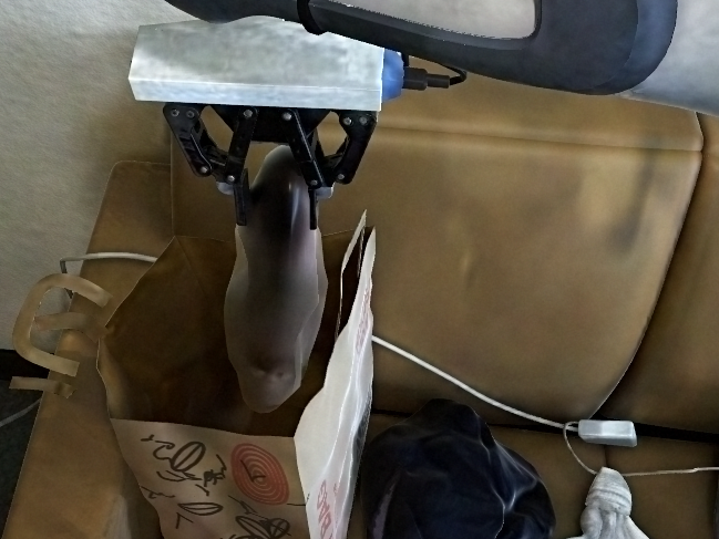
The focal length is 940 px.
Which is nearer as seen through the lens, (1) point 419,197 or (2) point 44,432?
(2) point 44,432

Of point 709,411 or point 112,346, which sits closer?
point 112,346

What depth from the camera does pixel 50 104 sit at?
3.944 ft

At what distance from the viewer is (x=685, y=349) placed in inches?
46.23

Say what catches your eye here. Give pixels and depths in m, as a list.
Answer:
- dark navy cloth (413,500): 1.066 m
- white charger (606,428): 1.294 m
- white socks (608,494): 1.217 m

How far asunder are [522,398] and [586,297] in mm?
196

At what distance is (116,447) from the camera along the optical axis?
0.96 metres

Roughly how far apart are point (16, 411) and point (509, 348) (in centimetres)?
100.7

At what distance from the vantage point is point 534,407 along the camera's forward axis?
128.2 cm

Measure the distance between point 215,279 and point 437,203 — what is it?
0.26 metres

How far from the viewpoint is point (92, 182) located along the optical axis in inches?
51.86

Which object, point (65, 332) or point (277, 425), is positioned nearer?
point (65, 332)

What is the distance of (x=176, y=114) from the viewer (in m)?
0.61

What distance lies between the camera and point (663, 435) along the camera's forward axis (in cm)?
143.4

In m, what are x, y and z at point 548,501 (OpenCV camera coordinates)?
(0.238, 0.292, 1.188)

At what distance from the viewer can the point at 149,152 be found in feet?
4.14

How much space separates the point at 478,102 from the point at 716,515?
0.62 metres

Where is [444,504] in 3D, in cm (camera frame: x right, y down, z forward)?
(9.6, 26.4, 106.4)
